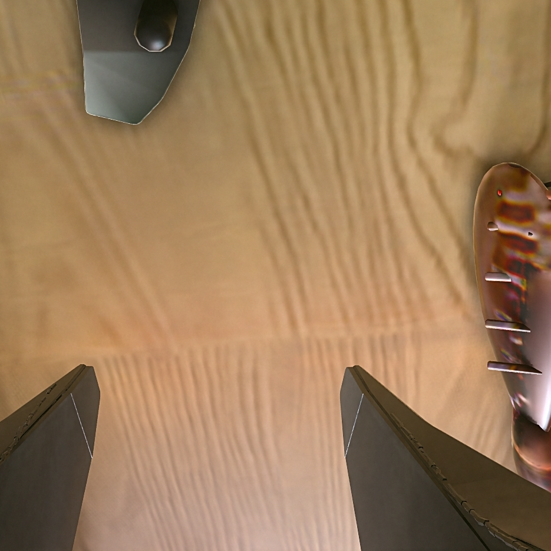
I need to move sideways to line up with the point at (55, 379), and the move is 70 millimeters to the left.
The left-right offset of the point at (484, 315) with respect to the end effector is 91 millimeters to the right.
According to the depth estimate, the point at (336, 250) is 244 millimeters from the camera.
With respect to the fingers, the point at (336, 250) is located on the right.
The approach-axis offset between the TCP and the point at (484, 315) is 73 millimeters.
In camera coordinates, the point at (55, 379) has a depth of 275 millimeters.
